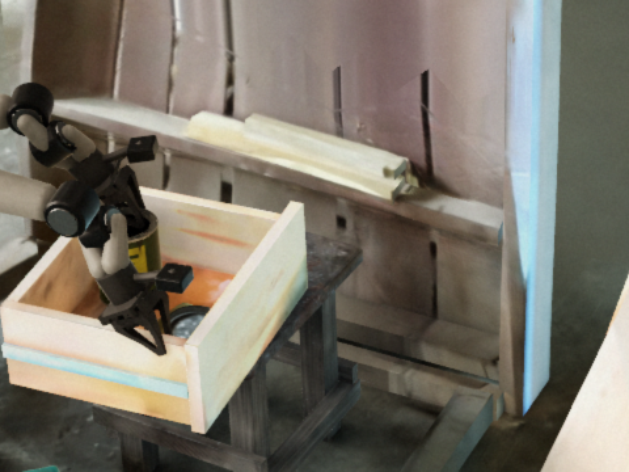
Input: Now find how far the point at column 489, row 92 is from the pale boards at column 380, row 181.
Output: 0.25 m.
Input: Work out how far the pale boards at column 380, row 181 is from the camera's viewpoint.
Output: 3.97 m.
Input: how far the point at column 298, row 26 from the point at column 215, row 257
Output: 0.45 m.
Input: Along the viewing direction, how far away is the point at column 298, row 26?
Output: 3.97 m.
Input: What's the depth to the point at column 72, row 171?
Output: 3.62 m.
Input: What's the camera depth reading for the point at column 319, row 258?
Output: 3.84 m.
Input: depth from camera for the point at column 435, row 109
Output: 3.92 m.
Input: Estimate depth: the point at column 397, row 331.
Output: 4.11 m.
